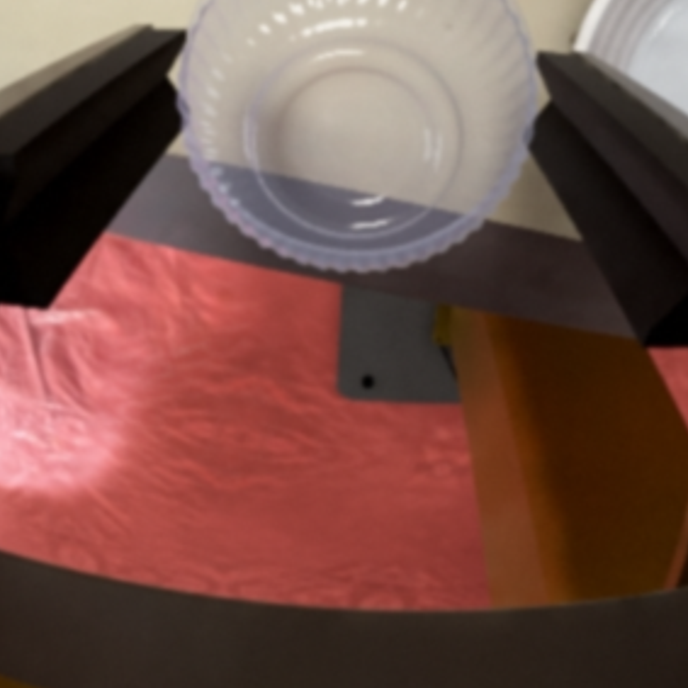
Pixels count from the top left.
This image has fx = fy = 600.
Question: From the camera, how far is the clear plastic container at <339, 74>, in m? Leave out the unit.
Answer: 0.091

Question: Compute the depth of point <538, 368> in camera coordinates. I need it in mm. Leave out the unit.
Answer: 499

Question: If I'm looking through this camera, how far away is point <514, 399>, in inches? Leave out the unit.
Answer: 18.9

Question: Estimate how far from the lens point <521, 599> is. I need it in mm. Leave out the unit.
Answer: 400

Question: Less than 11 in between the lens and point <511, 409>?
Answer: No

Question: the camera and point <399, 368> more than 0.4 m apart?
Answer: Yes

